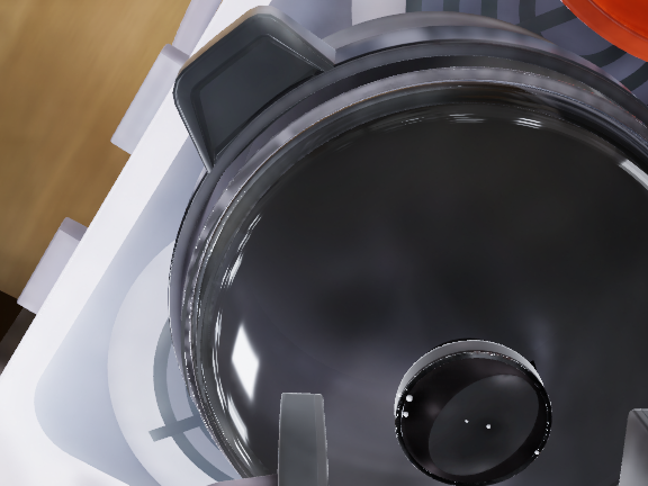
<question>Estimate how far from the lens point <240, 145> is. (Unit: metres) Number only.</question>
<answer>0.198</answer>
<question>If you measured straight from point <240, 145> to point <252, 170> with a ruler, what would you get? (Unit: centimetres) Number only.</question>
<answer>0.6</answer>
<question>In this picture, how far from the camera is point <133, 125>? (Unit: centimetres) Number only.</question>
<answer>31.5</answer>
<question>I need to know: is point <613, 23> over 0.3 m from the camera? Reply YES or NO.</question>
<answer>NO</answer>
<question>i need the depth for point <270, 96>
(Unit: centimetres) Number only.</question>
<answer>19.8</answer>
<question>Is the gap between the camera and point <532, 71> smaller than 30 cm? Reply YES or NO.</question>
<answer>YES</answer>
